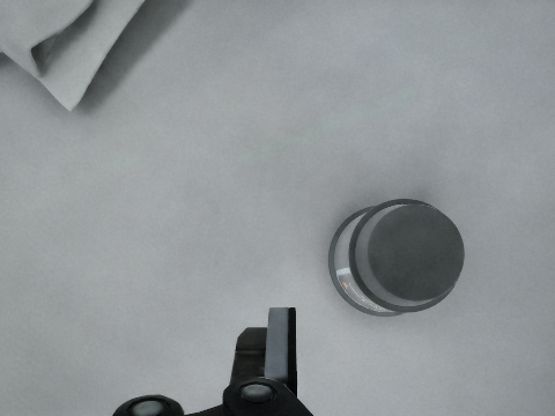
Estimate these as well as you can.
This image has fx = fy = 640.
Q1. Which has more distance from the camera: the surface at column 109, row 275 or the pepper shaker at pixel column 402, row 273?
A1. the surface at column 109, row 275

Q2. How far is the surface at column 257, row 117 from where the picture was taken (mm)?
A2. 268 millimeters

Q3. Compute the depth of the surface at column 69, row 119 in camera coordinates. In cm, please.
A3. 26.9 centimeters

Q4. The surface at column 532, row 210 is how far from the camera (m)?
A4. 0.261 meters

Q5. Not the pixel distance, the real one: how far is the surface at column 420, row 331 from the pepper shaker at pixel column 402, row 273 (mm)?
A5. 77 millimeters

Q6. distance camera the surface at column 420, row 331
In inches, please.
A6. 10.1 inches

